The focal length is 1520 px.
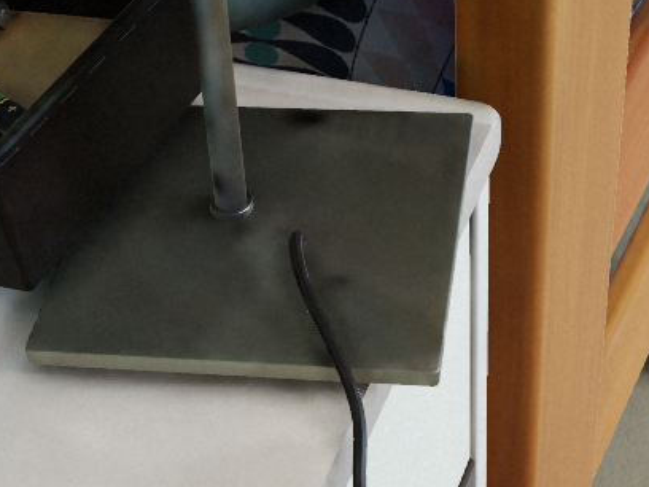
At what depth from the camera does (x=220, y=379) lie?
1.799ft

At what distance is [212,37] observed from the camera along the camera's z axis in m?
0.538

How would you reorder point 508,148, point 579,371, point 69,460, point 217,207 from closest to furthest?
point 69,460 < point 217,207 < point 508,148 < point 579,371

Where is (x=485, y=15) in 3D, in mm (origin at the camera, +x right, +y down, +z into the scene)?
(68, -96, 647)

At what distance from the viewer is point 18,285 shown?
0.564 m

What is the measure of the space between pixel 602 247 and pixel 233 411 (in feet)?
1.191

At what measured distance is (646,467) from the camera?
54.82 inches

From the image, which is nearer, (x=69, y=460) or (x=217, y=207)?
(x=69, y=460)

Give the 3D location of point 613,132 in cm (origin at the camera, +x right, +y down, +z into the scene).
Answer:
(15.1, -5.8, 79.6)

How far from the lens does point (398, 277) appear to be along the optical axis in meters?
0.563

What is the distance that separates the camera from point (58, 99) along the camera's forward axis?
0.541 meters

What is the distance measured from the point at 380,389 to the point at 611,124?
28.7cm

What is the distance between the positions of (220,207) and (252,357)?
0.264 ft

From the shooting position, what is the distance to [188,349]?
1.778ft

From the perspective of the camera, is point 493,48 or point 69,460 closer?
point 69,460

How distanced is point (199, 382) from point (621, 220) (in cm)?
42.4

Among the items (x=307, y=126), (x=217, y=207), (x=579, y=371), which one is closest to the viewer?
(x=217, y=207)

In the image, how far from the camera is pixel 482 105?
671mm

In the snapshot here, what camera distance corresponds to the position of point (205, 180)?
615 mm

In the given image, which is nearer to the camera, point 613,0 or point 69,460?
point 69,460

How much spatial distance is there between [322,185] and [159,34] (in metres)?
0.089

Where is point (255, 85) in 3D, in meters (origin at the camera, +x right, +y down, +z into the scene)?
(-0.031, -0.072, 0.690)

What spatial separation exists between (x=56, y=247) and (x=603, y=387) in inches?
20.07
